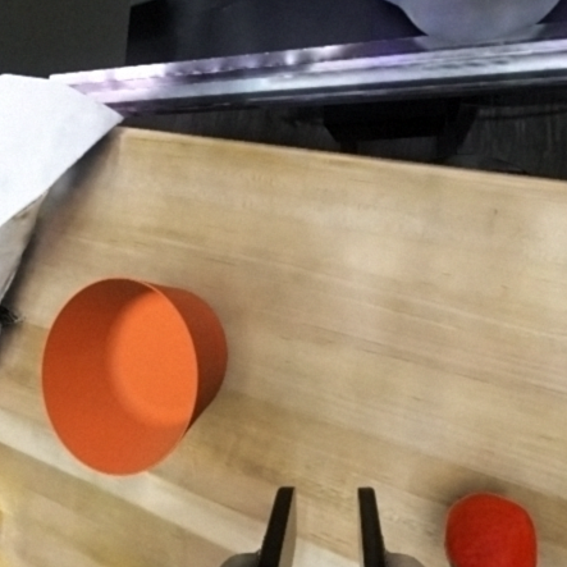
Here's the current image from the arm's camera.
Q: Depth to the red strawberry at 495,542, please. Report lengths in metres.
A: It's roughly 0.163 metres from the lens.
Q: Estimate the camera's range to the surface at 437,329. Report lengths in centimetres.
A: It's about 20.1 centimetres away.
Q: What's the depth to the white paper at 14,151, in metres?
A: Roughly 0.323 metres from the viewpoint.
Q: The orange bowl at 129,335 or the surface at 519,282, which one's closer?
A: The surface at 519,282 is closest.
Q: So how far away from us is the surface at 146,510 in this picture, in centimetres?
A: Depth: 30.1 centimetres.
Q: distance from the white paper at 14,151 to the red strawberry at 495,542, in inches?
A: 17.5 inches
